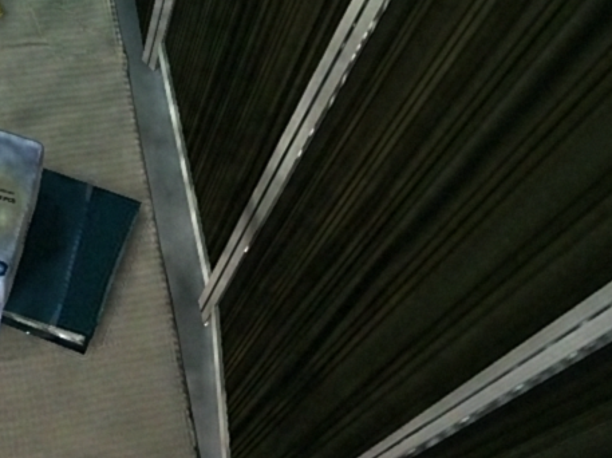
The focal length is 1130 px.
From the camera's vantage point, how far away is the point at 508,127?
102.2cm

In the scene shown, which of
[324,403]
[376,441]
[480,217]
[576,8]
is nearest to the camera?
[576,8]

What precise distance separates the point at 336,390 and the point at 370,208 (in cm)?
26.9

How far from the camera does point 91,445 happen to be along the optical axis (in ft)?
4.662

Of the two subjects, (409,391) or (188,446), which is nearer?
(409,391)

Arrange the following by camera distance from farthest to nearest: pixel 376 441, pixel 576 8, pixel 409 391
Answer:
1. pixel 376 441
2. pixel 409 391
3. pixel 576 8

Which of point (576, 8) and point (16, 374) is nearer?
point (576, 8)

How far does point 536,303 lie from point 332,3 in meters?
0.644

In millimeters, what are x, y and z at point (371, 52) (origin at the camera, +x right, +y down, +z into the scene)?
(79, -211, 1373)

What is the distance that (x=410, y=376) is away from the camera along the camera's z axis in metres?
1.240

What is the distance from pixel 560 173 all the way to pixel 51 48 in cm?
92.4

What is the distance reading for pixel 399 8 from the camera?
1.283m

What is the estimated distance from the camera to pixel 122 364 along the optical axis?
4.832 ft

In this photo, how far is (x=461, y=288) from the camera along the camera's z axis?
1115mm

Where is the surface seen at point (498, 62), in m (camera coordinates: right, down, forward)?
(0.176, -0.152, 1.044)

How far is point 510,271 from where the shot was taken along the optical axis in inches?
39.94

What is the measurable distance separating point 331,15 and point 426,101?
332 mm

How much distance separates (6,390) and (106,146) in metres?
0.374

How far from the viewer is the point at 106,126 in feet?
5.258

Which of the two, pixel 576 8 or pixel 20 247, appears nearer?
pixel 576 8

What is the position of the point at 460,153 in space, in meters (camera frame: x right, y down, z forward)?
(0.151, -0.074, 1.120)

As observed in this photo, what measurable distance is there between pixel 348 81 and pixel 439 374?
454 mm

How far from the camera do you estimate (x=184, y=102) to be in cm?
231.1
